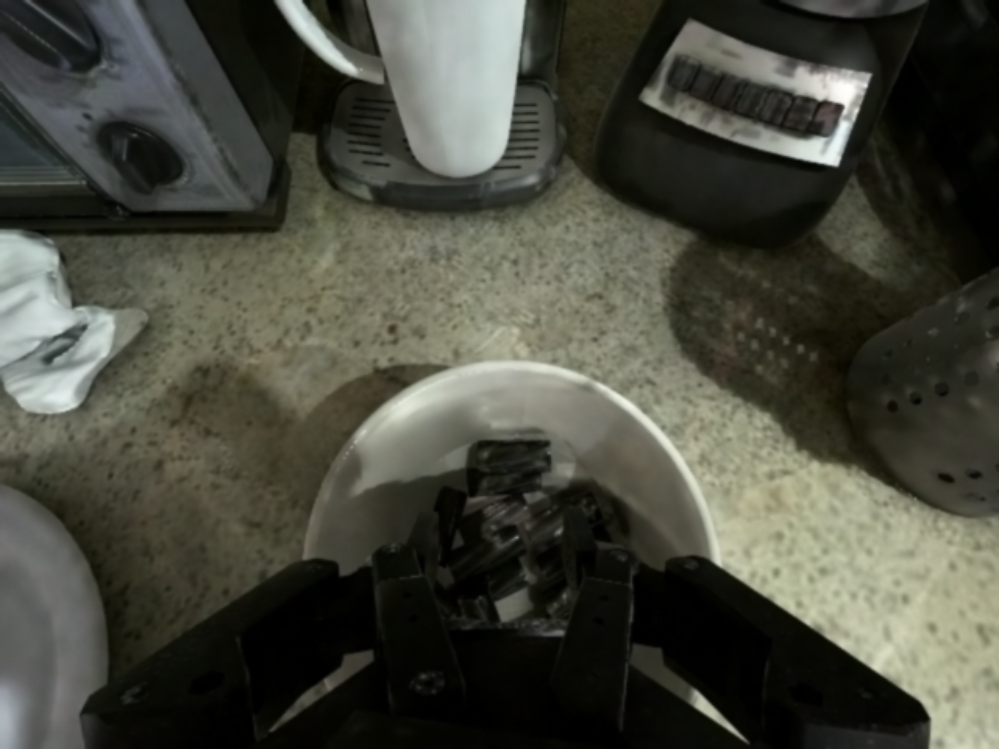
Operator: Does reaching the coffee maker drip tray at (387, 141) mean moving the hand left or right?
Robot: The coffee maker drip tray at (387, 141) is positioned to the gripper's left.
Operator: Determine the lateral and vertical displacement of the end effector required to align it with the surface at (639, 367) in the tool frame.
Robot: In the end effector's frame, pointing the fingers straight at the surface at (639, 367) calls for a shift of 8.4 cm to the right and 5.6 cm up.
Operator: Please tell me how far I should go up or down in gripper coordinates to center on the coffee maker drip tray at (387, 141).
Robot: In the tool frame, the vertical correction needed to align with the coffee maker drip tray at (387, 141) is 20.8 cm up.
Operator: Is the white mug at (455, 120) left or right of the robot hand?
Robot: From the hand's current position, the white mug is to the left.
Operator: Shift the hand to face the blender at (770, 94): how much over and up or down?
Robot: The lateral and vertical move bringing the gripper in line with the blender at (770, 94) is 14.1 cm to the right and 20.1 cm up.
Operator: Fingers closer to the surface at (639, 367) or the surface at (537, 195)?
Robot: From the fingertips, the nearer of the surface at (537, 195) and the surface at (639, 367) is the surface at (639, 367).
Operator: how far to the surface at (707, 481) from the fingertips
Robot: Right now, the surface at (707, 481) is 14.6 cm from the gripper tips.
